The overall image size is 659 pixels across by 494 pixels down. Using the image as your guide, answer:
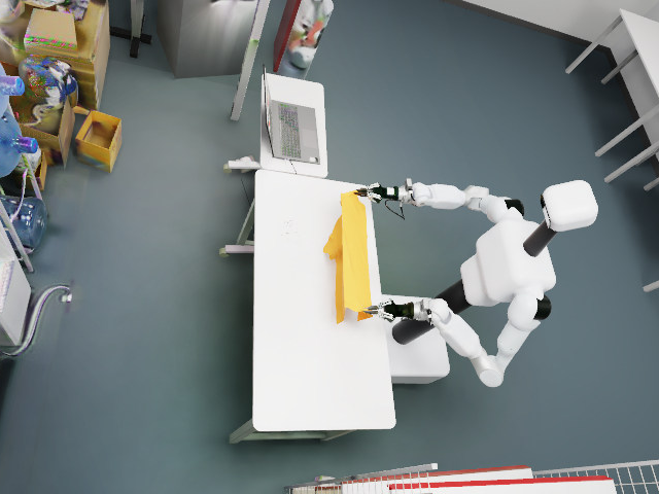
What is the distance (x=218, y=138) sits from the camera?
3338mm

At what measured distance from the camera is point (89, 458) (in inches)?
89.86

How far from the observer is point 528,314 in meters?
1.816

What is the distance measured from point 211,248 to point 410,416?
1.542 meters

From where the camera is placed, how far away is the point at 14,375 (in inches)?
91.75

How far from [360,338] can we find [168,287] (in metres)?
1.206

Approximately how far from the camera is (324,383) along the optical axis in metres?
2.030

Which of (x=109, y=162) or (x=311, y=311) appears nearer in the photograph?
(x=311, y=311)

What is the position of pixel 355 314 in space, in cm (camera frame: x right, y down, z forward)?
(11.8, 30.3, 222.2)

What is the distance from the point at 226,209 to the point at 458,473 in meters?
1.982

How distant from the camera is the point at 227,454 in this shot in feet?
8.157

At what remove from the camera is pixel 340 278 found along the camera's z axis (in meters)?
2.126

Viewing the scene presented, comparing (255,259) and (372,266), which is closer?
(255,259)

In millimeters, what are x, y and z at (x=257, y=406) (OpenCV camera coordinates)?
(-275, 611, 1899)

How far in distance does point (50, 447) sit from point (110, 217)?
1.226 meters

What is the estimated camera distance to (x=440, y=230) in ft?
11.960

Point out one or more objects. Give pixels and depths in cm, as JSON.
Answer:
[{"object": "yellow-brown carton", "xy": [102, 151], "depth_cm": 279.1}, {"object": "grey laptop", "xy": [293, 130], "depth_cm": 256.6}, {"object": "grey post", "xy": [250, 53], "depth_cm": 293.9}]
